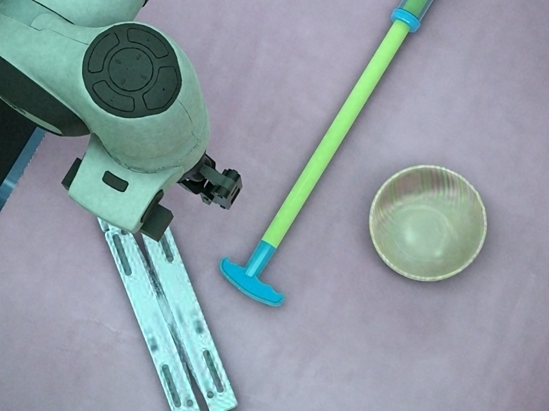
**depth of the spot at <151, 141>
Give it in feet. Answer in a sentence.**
The z-distance from the camera to the spot at <151, 141> is 3.8 feet.

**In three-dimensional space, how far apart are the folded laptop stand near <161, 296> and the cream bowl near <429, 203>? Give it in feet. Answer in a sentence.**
The 3D distance between the folded laptop stand near <161, 296> and the cream bowl near <429, 203> comes to 1.0 feet.

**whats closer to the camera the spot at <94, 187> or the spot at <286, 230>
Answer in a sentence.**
Of the two, the spot at <94, 187> and the spot at <286, 230>, the one nearest the camera is the spot at <94, 187>.

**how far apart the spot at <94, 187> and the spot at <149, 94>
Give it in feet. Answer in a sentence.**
The 3D distance between the spot at <94, 187> and the spot at <149, 94> comes to 0.5 feet.

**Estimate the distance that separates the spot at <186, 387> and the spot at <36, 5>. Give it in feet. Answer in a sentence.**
As the crow flies, the spot at <186, 387> to the spot at <36, 5> is 1.9 feet.

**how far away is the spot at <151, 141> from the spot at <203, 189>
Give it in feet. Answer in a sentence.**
The actual distance between the spot at <203, 189> and the spot at <151, 141> is close to 0.8 feet.

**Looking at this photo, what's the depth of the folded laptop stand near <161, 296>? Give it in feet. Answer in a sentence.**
Relative to the camera, the folded laptop stand near <161, 296> sits at a depth of 5.4 feet.

